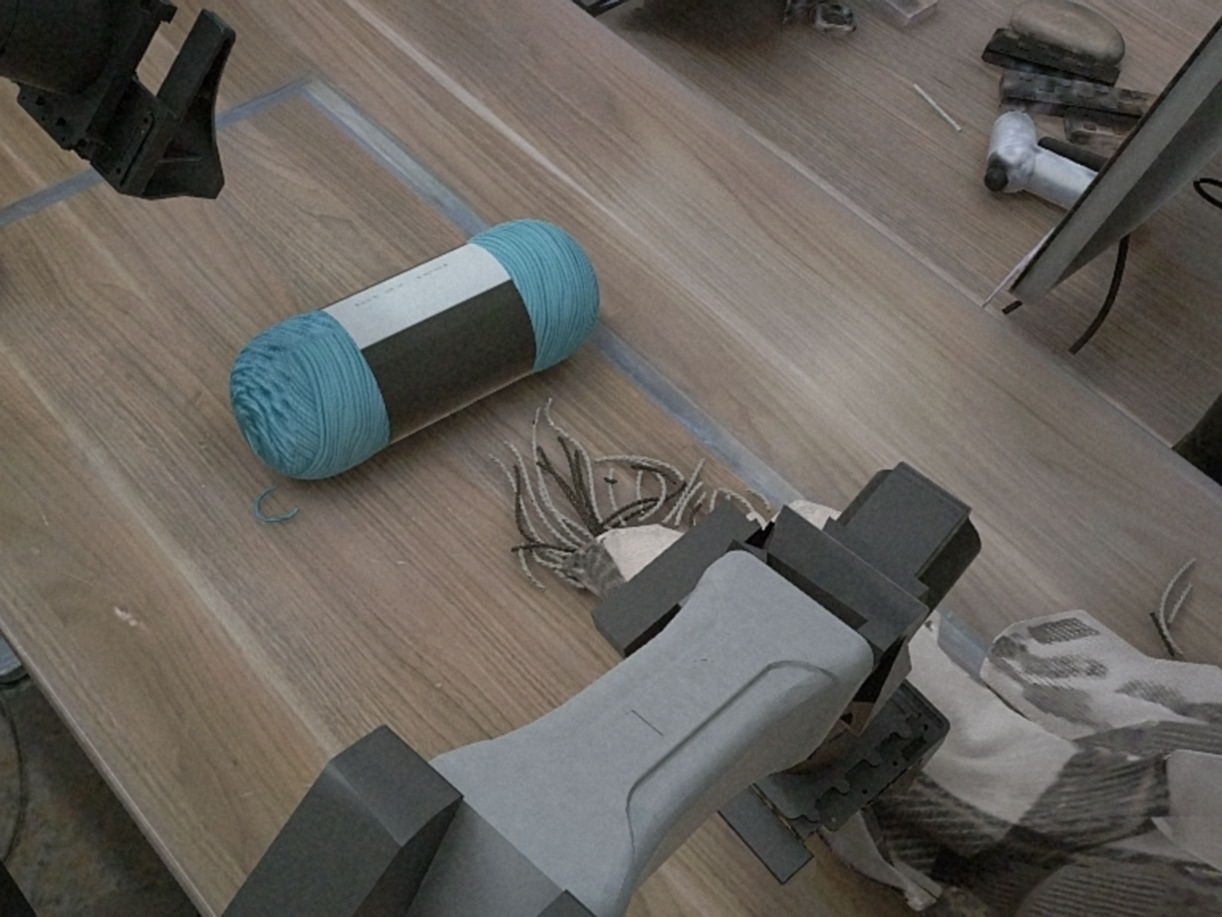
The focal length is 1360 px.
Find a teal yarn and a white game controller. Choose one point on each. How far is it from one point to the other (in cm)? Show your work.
Teal yarn: pixel (419, 349), depth ≈ 89.6 cm
White game controller: pixel (1063, 180), depth ≈ 124.4 cm
Offset in the image plane ≈ 58.6 cm
Depth offset = 124.4 − 89.6 = 34.8 cm
Straight-line distance = √(offset in the image plane² + depth offset²) = √(58.6² + 34.8²) = 68.2 cm
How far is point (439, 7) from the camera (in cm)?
126.4
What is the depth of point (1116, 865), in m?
0.74
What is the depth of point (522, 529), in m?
0.91
